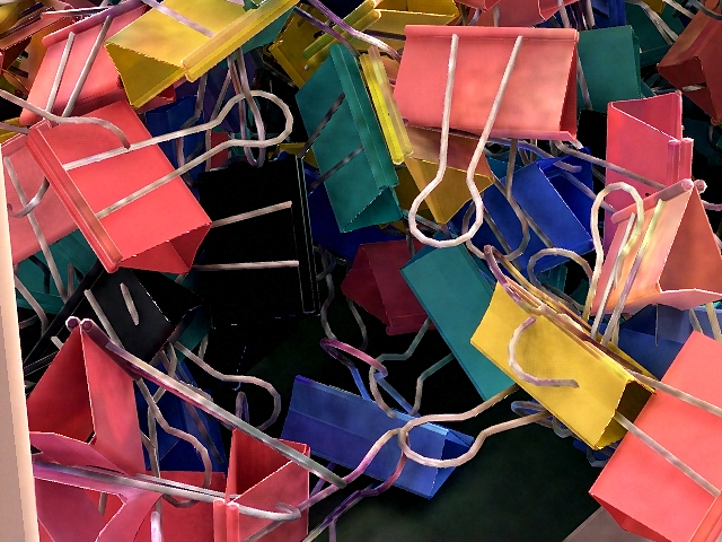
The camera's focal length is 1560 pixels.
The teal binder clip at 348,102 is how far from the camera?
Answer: 15.9 inches
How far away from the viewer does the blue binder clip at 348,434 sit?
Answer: 15.3 inches
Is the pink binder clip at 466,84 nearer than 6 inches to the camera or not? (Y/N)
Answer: N
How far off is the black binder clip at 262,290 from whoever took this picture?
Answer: 15.3 inches
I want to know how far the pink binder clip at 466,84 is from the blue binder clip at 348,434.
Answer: 3.6 inches
